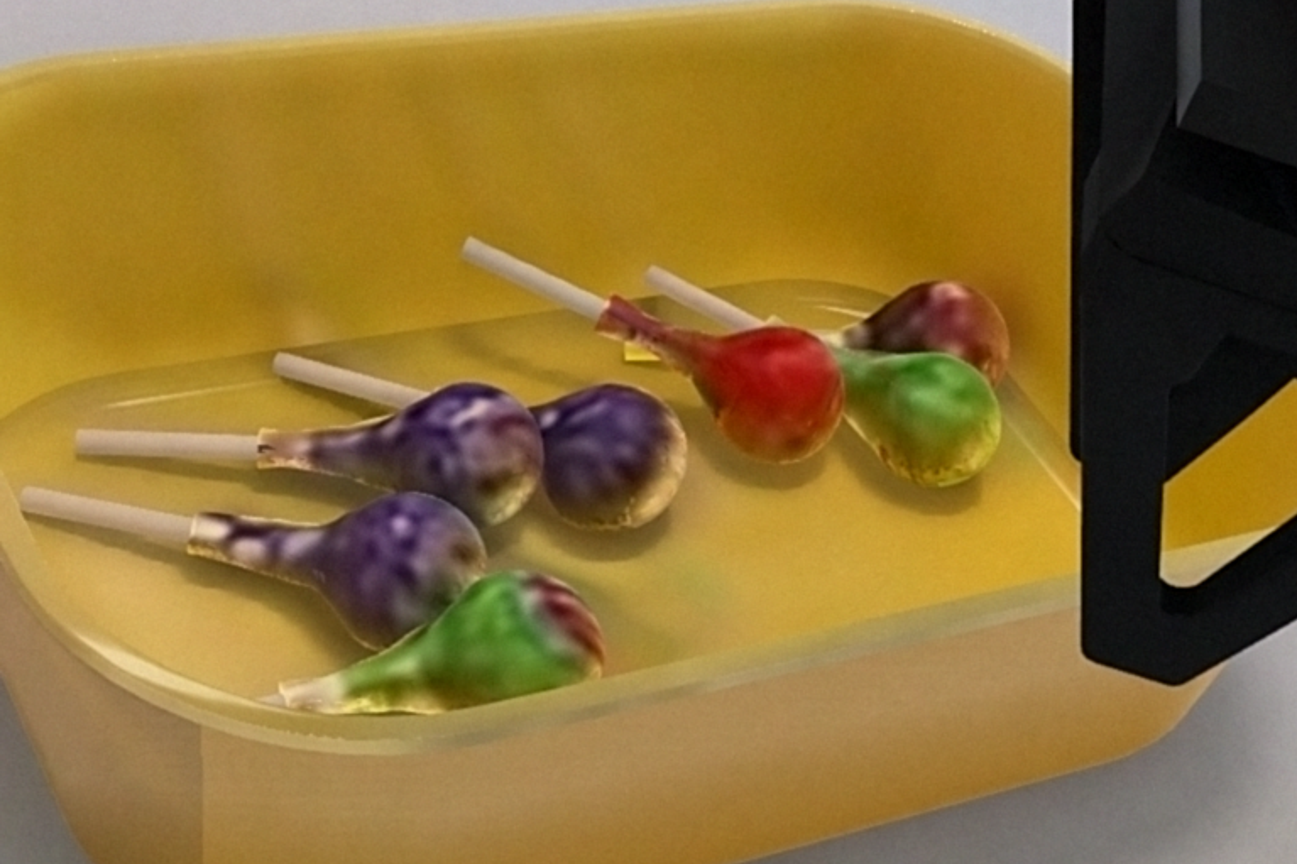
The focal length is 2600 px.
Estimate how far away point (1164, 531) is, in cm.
51.0
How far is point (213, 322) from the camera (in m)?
0.482
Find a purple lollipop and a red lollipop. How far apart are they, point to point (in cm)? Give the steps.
Purple lollipop: pixel (597, 455), depth ≈ 46.9 cm
Red lollipop: pixel (782, 369), depth ≈ 49.5 cm
Difference in the image plane ≈ 3.7 cm
Depth difference = 49.5 - 46.9 = 2.6 cm
Straight-line distance = √(difference in the image plane² + depth difference²) = √(3.7² + 2.6²) = 4.5 cm
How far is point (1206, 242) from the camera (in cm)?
27.4
